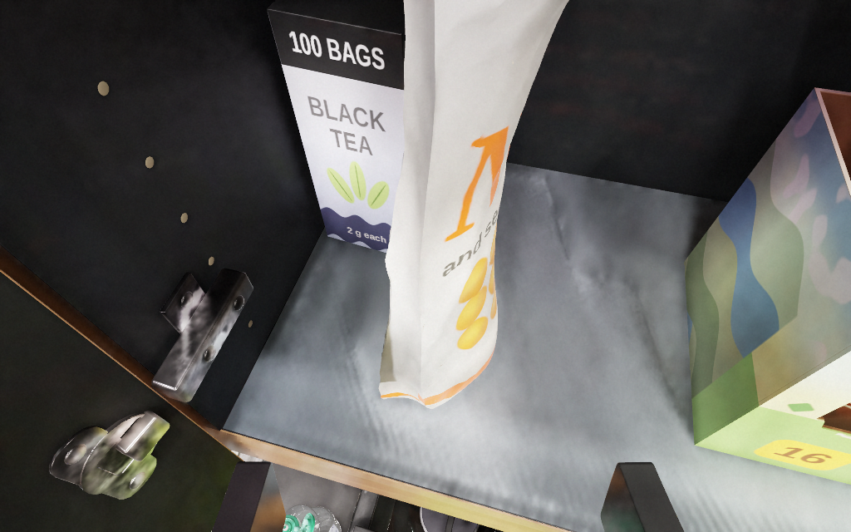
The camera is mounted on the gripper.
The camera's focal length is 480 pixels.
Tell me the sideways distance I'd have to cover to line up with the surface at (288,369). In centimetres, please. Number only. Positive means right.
-9.0
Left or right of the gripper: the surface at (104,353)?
left
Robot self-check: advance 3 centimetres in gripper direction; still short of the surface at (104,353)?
yep
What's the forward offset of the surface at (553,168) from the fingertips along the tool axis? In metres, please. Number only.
0.311
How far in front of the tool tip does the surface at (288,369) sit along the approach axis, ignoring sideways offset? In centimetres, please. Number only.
14.7
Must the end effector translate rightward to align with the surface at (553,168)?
yep
